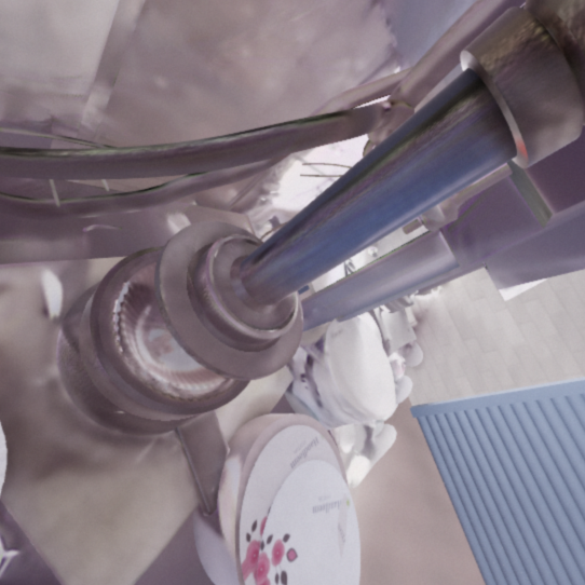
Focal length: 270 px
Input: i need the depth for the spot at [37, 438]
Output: Roughly 26.0 centimetres from the viewpoint.
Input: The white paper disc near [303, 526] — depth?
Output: Roughly 34.8 centimetres.
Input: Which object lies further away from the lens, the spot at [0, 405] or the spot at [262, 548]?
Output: That's the spot at [262, 548].
